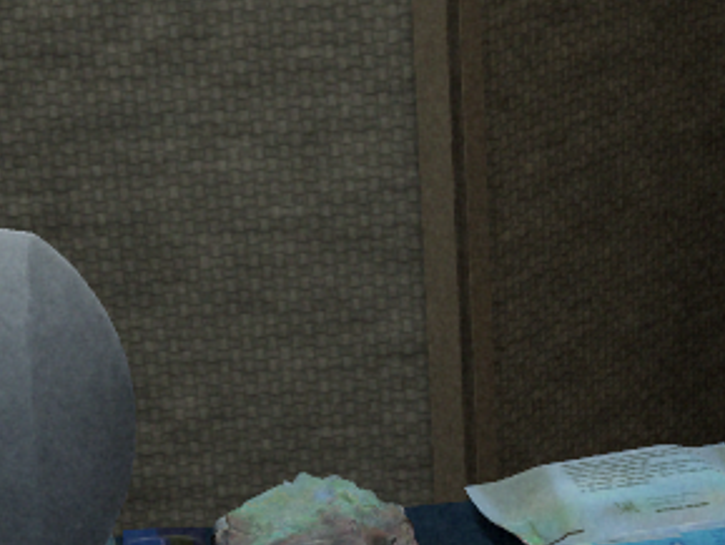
Pixel [314, 16] is at a depth of 175 cm.
The real-world distance between pixel [558, 438] and pixel [693, 508] is approximately 71 cm.
From where the picture was taken, pixel [608, 26] is about 191 cm away.
The straight-line distance between pixel [56, 488] and pixel [314, 16] is 127 cm.
The estimated depth of pixel [693, 508] from the camera is 124 cm.
Out of pixel [56, 488] and pixel [169, 337], closest to the camera is pixel [56, 488].
The distance separating pixel [169, 337] and pixel [608, 26] is roughly 48 cm.
The camera is separated from pixel [211, 302] by 182 cm.
